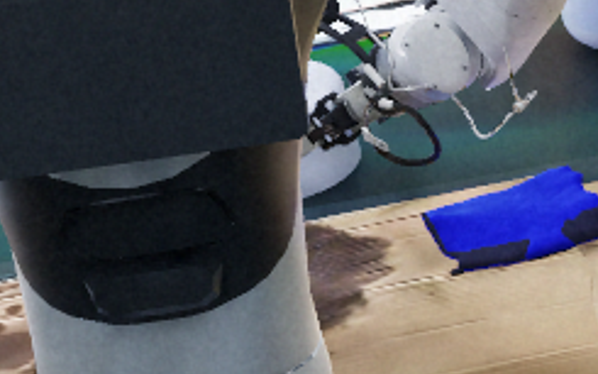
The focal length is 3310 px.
Quick one: depth of the blue cloth @ (513, 216)? It's 9.9 feet away.
Say which is more distant from the camera: the spot at pixel (72, 265) or the spot at pixel (372, 116). The spot at pixel (372, 116).
I want to know how far the spot at pixel (264, 360) is from the camera. Close to 8.2 feet.
Tell me how far into the scene the spot at pixel (18, 1) sits, measured from the camera. Roughly 7.6 feet.
Seen from the camera, which is farther off, the spot at pixel (318, 8) or the spot at pixel (499, 336)? The farther one is the spot at pixel (499, 336).
